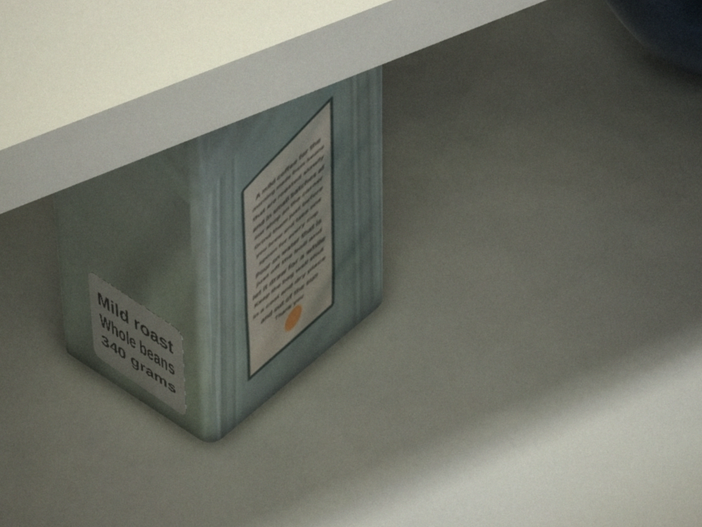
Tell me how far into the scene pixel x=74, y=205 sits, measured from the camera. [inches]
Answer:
approximately 39.0 inches
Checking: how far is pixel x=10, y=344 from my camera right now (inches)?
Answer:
approximately 41.0 inches
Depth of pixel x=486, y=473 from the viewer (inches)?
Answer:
approximately 39.2 inches
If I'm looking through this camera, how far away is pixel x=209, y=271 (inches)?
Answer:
approximately 37.9 inches
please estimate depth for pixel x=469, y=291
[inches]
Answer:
approximately 41.7 inches
